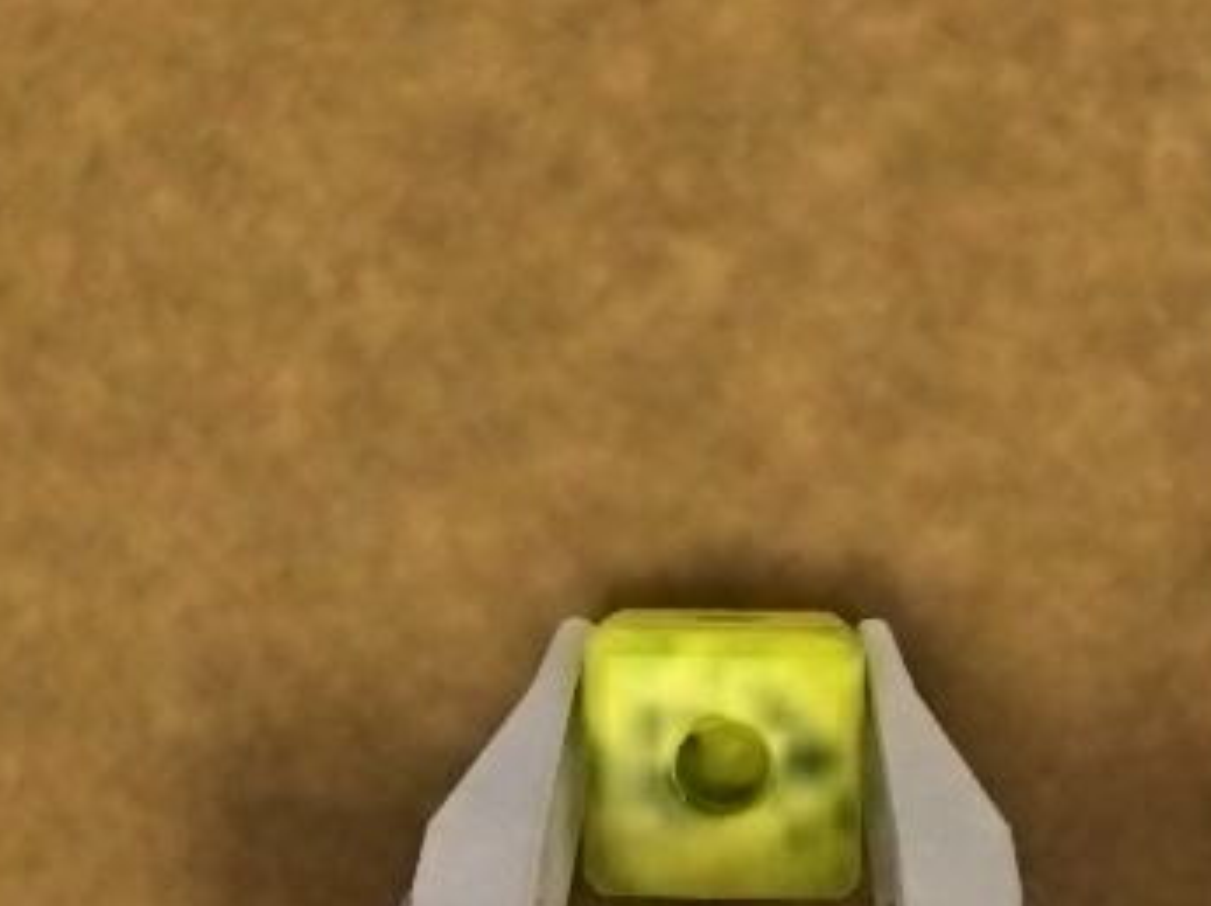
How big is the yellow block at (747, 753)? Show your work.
Physical span ≈ 3.4 cm
Endpoints: (584, 753), (863, 753)
Span in the image = 863 - 584 = 279 px
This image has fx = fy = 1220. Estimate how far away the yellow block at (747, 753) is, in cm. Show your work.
Distance from the camera = focal length * physical span / span in the image = 1220 * 3.4 / 279 = 14.9 cm
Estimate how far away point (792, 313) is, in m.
0.184
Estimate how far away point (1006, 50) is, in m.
0.189
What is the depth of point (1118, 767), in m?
0.178
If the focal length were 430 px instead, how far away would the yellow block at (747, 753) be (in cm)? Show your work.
Distance from the camera = focal length * physical span / span in the image = 430 * 3.4 / 279 = 5.2 cm
